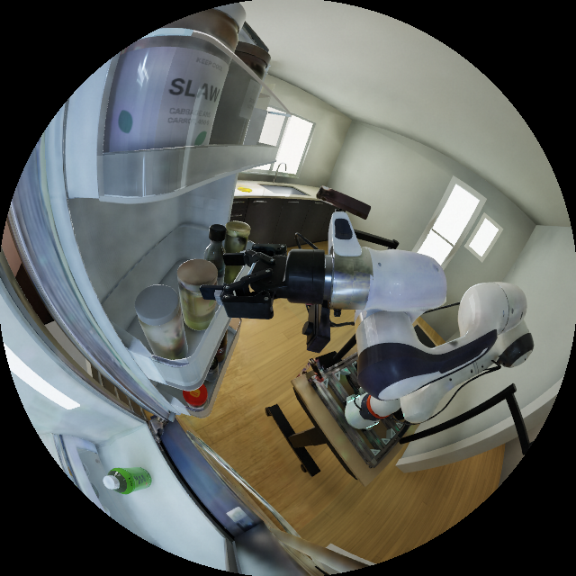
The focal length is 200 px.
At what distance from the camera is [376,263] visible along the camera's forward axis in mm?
224

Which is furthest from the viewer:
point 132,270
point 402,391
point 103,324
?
point 132,270

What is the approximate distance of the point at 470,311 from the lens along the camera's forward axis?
0.24m

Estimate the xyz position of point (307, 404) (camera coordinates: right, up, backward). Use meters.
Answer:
(0.082, -0.492, -0.743)

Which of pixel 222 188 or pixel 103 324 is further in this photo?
pixel 222 188

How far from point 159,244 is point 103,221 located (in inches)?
7.01

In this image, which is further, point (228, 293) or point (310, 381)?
point (310, 381)

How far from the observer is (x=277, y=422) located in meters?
1.11

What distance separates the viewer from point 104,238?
192 mm

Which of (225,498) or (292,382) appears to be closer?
(225,498)

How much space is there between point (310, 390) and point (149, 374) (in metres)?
0.71

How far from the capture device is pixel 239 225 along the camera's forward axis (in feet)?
1.27

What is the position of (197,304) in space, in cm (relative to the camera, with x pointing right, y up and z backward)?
(-14.4, -2.7, -29.6)

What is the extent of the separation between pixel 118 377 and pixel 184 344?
126mm

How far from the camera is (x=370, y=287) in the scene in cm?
22.2

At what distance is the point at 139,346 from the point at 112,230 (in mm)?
172

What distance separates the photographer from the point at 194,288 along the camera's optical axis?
0.27 meters

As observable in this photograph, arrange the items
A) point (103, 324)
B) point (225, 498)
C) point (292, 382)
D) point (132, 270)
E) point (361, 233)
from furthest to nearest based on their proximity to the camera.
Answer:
point (292, 382) > point (361, 233) > point (225, 498) > point (132, 270) > point (103, 324)

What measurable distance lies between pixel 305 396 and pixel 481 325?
0.73m

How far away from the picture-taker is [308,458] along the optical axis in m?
0.96

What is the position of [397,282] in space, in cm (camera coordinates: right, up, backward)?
(13.2, 0.7, -21.7)

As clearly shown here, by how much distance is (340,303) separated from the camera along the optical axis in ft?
0.79

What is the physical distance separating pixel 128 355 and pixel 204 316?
151 mm
